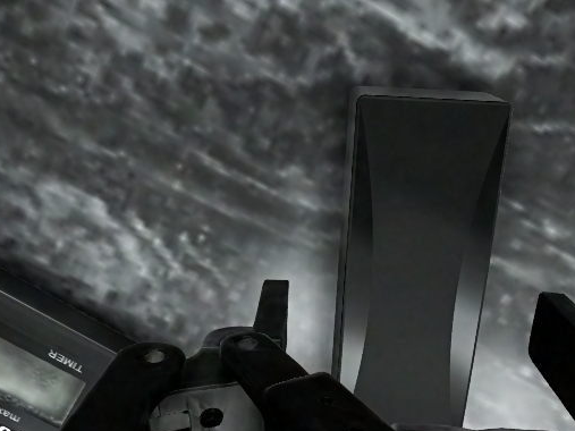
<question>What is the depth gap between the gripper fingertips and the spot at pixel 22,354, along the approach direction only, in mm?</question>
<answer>Still 12 mm.</answer>
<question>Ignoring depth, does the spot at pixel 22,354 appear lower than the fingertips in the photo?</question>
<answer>Yes.</answer>
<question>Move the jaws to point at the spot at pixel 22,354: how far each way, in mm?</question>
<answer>133 mm left and 27 mm down should do it.</answer>
